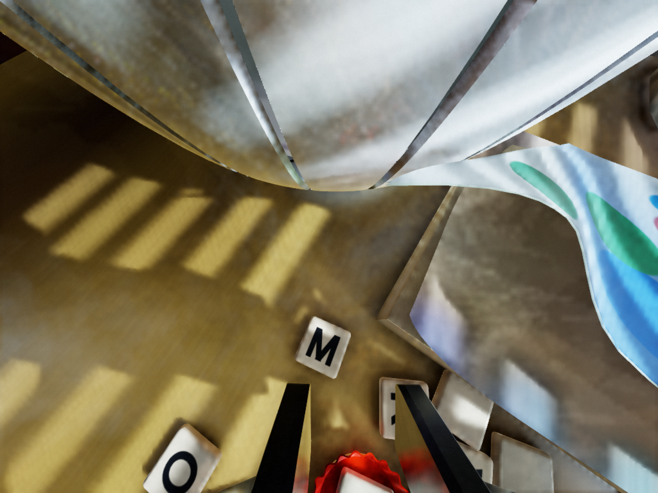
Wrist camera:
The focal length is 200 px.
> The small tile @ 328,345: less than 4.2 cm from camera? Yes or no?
no
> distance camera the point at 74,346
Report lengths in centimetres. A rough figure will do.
approximately 9 cm
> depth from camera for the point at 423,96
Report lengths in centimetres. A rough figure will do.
approximately 3 cm
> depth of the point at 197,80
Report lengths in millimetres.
approximately 26 mm
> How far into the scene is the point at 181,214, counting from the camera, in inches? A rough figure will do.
approximately 4 in
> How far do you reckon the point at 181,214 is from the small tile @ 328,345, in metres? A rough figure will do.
approximately 0.10 m
